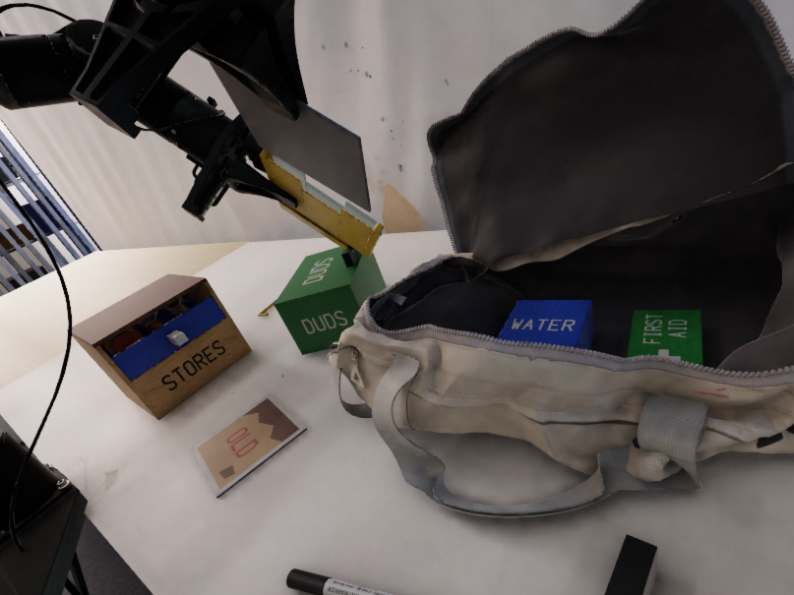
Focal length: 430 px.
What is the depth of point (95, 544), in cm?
155.4
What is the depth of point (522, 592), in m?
0.28
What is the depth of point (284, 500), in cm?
41.9
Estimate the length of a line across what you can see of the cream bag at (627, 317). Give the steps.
Real size ≈ 37.7 cm
Edge pixels: (602, 30), (643, 489)
Size in pixels = √((643 − 602)² + (489 − 30)²) = 461 px
